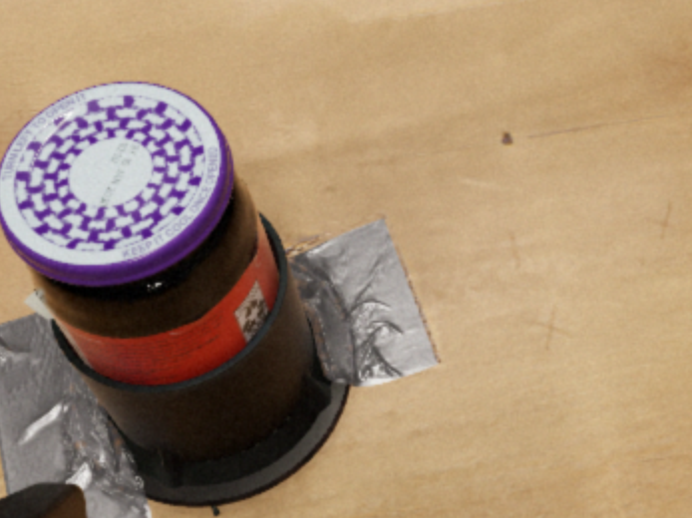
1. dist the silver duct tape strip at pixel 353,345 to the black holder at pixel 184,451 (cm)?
7.6 centimeters
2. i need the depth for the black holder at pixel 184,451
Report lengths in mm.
409 millimeters
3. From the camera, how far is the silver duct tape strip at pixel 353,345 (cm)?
44.3 centimeters
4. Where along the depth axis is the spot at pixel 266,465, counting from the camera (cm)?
42.0 centimeters
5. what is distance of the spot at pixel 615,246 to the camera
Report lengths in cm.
45.4 centimeters
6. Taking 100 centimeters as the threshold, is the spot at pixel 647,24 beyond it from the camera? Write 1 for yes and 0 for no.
0
